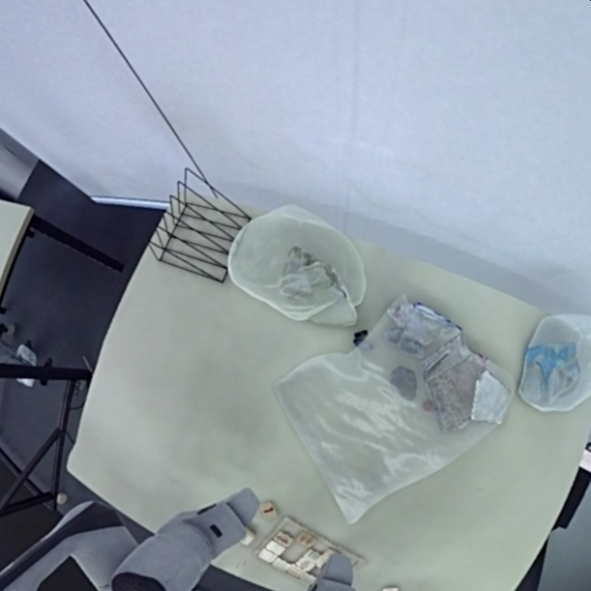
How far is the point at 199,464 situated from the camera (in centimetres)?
55.0

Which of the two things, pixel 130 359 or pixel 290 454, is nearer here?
pixel 290 454

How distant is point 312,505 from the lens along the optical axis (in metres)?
0.511

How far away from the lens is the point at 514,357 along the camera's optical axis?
54.0cm

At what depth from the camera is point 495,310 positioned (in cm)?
56.7

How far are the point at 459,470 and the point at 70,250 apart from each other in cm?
223.0

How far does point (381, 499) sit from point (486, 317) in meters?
0.426

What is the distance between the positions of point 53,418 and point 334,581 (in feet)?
6.197

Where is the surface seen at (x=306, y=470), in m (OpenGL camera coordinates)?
(0.025, -0.336, -0.531)

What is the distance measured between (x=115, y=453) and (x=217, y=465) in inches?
10.35

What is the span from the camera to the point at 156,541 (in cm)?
26.3

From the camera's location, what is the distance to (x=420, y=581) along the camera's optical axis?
434 mm

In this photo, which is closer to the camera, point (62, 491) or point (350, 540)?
point (350, 540)

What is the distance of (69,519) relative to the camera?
244mm

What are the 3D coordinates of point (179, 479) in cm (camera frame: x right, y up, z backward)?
(-24.4, -39.0, -54.5)

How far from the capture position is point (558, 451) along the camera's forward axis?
1.544ft
